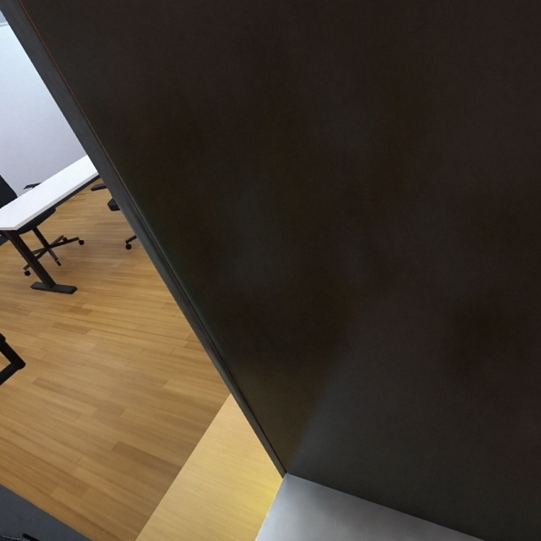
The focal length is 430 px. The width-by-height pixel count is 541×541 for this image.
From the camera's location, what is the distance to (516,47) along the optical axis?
9.50 inches

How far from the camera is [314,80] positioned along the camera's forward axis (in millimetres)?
305

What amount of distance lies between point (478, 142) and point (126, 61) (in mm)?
287

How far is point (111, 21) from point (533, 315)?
1.358ft

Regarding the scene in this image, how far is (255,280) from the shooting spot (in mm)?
477

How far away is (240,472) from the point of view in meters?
1.81

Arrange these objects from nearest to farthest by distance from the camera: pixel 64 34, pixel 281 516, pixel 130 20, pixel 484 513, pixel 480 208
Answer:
pixel 480 208, pixel 130 20, pixel 64 34, pixel 484 513, pixel 281 516

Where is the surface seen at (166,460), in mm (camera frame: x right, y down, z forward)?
(-479, 872, 1983)

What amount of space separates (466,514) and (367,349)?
0.33 meters

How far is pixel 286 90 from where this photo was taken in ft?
1.04

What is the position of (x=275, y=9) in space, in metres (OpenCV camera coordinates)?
(0.003, -0.173, 0.286)

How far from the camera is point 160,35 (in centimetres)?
33.6

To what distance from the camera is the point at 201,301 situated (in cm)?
55.4

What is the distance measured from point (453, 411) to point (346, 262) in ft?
0.71

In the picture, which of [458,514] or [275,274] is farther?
[458,514]

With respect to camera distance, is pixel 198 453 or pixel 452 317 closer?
pixel 452 317

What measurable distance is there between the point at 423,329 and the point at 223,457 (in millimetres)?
1707

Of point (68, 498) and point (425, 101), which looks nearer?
point (425, 101)

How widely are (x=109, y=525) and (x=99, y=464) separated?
0.34 meters

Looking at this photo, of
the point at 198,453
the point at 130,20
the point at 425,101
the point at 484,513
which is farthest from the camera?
the point at 198,453

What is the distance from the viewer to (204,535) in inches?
64.84

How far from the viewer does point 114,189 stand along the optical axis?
488 mm

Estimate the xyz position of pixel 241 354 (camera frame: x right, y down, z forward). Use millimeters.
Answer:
(-40, 116, 596)
